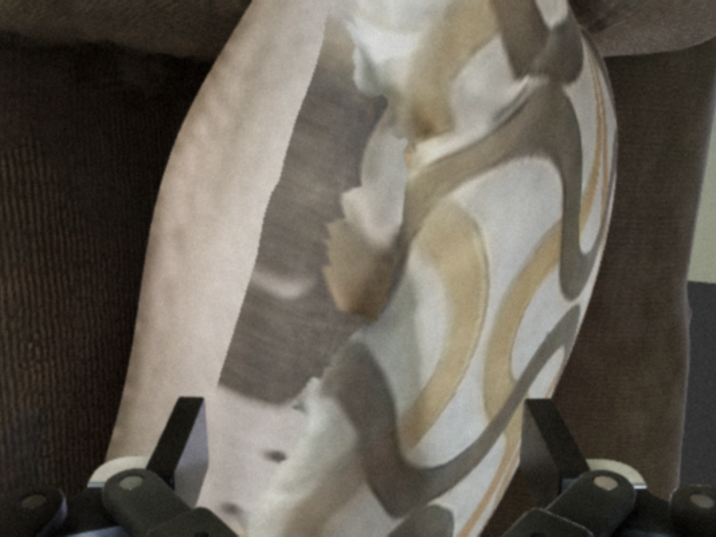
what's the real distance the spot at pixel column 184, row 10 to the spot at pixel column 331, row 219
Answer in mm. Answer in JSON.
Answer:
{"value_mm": 107}
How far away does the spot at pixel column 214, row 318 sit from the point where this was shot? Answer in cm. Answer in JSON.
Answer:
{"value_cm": 23.2}
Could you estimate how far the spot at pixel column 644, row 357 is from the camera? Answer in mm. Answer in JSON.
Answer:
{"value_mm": 638}
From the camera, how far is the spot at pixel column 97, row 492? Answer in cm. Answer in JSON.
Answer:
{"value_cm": 16.5}
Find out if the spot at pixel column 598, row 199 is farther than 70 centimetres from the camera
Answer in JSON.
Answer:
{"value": false}
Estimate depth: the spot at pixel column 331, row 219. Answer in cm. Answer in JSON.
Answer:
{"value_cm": 21.9}
